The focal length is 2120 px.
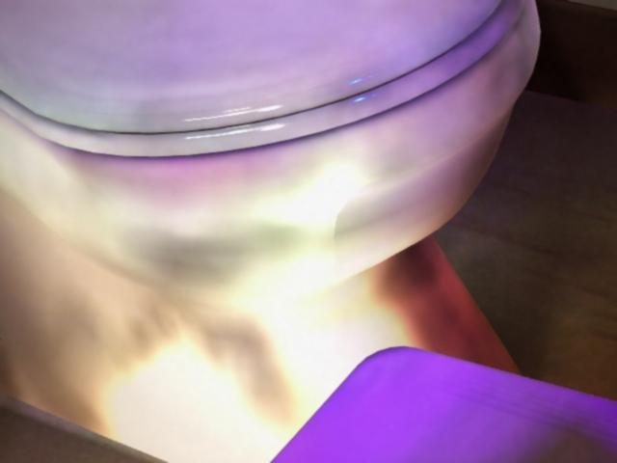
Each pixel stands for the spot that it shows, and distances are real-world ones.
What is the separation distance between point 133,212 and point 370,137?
0.611 ft

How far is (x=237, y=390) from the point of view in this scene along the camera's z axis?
1.620m

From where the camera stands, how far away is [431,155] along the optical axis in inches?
54.82

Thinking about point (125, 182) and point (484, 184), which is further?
point (484, 184)

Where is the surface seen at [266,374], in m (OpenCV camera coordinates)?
(-0.032, 0.108, 1.599)

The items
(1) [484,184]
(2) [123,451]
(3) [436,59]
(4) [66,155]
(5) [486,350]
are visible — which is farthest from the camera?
(1) [484,184]

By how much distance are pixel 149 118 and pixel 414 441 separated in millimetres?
761

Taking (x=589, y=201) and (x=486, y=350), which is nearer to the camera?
(x=486, y=350)

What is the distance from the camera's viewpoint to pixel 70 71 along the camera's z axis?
1425 mm

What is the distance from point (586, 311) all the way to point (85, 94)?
0.575 m

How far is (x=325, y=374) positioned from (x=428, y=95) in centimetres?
31.2

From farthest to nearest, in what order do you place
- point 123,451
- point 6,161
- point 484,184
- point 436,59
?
point 484,184
point 123,451
point 6,161
point 436,59

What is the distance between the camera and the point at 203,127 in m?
1.360

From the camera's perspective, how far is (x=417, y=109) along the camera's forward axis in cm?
136.0

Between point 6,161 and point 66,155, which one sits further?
point 6,161

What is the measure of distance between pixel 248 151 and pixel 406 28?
0.424ft

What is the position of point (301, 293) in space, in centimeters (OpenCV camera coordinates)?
(-0.5, 4.5, 155.0)

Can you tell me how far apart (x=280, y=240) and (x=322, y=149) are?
0.354 feet

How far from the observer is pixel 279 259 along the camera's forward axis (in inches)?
57.94

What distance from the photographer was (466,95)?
1.373 metres

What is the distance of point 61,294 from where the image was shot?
1.727 m

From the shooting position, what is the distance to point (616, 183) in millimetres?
1927

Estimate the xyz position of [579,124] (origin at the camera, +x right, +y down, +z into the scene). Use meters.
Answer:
(0.258, -0.101, 2.012)
